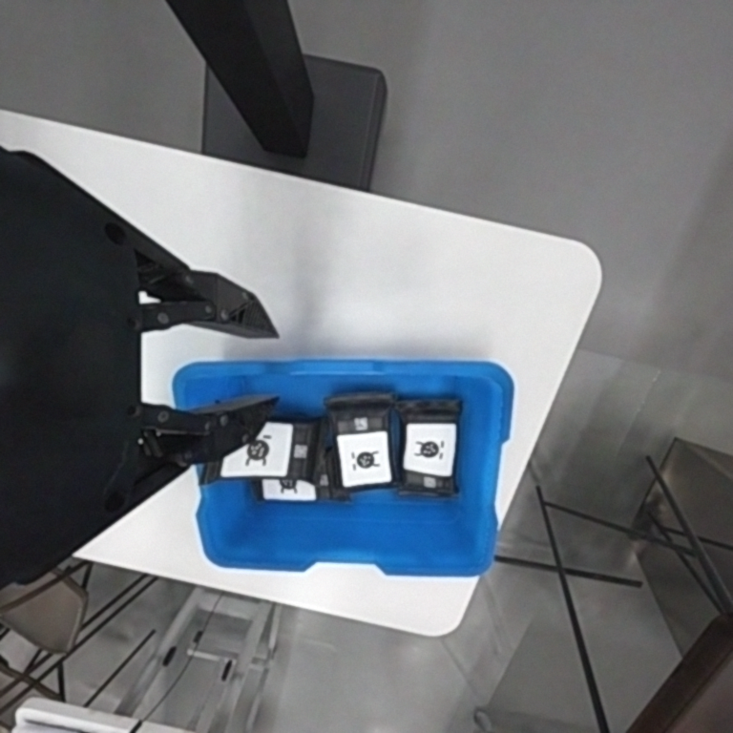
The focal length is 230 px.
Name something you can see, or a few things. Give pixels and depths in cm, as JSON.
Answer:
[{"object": "black packet", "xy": [429, 448], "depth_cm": 26.8}]

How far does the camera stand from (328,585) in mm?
359

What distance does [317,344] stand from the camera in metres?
0.282

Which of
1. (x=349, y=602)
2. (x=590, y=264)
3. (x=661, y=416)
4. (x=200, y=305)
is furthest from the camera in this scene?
(x=661, y=416)

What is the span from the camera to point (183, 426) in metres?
0.095

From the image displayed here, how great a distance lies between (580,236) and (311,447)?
1266 mm

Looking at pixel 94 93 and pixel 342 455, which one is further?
pixel 94 93

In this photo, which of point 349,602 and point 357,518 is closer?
point 357,518

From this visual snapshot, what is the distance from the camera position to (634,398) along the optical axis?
3.359 ft

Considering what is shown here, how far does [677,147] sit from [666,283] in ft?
1.571

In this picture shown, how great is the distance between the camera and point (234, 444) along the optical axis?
0.421 feet

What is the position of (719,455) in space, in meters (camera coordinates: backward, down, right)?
(-1.052, 0.410, 1.621)

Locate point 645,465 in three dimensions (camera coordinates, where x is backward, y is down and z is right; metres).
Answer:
(-1.086, 0.469, 1.325)

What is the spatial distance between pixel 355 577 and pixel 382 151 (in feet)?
4.147

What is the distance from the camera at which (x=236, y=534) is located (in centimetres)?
28.1

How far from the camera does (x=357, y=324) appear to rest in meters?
0.275

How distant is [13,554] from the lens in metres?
0.042

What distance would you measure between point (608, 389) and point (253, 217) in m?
1.454
